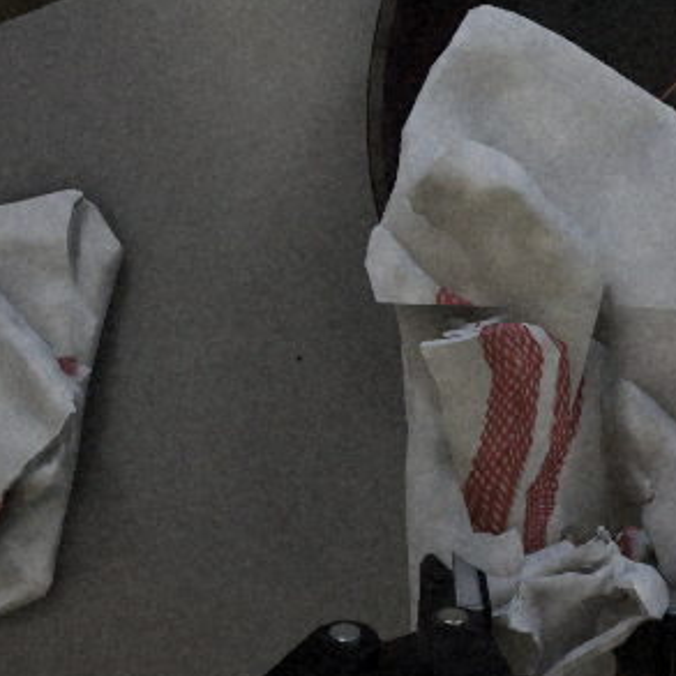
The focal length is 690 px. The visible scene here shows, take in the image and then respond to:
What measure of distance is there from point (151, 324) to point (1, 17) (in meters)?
1.141

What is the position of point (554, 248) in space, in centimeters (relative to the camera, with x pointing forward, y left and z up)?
(13.1, -4.2, 1.7)

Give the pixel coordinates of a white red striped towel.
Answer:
(550, 395)

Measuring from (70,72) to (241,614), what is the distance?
0.293m

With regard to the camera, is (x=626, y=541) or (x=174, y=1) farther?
(x=174, y=1)

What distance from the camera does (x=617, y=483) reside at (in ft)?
0.502

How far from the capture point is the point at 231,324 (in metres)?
0.366

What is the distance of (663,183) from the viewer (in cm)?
13.6

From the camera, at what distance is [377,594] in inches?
14.86

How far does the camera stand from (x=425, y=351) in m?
0.130

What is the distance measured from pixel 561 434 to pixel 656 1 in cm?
27.2

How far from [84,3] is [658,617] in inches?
14.17

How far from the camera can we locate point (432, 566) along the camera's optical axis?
0.467ft

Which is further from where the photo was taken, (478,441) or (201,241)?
(201,241)

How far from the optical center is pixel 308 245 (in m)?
0.358

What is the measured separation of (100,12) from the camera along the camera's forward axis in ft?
1.160

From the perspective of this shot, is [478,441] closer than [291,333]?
Yes

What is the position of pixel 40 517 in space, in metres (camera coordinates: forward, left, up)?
(0.378, 0.159, -0.098)
